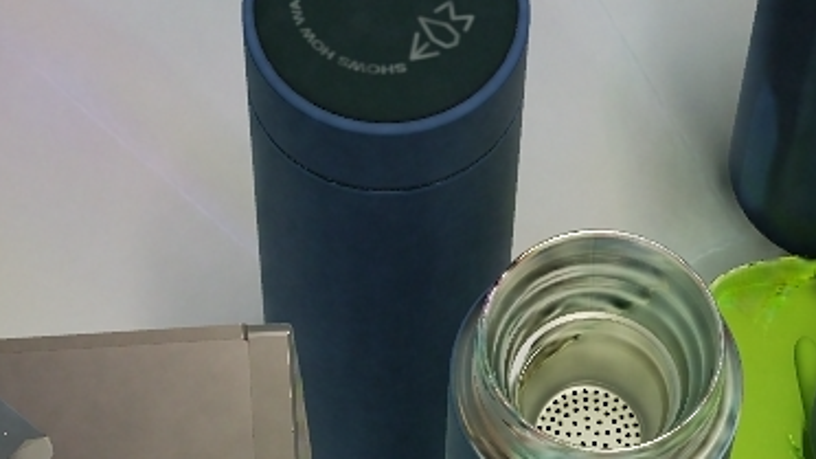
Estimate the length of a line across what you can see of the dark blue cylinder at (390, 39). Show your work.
Physical size: about 6.2 cm
Edges: (244, 39), (528, 39)
Size in the image = 528 - 244 = 284 px
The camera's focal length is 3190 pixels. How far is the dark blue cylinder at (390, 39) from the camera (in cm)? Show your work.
Distance = focal length * physical size / size in the image = 3190 * 6.2 / 284 = 69.6 cm
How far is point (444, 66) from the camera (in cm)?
69.1
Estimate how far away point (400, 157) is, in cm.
69.3
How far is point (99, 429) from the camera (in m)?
0.43
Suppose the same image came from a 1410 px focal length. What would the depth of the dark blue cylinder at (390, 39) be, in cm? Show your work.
Distance = focal length * physical size / size in the image = 1410 * 6.2 / 284 = 30.8 cm
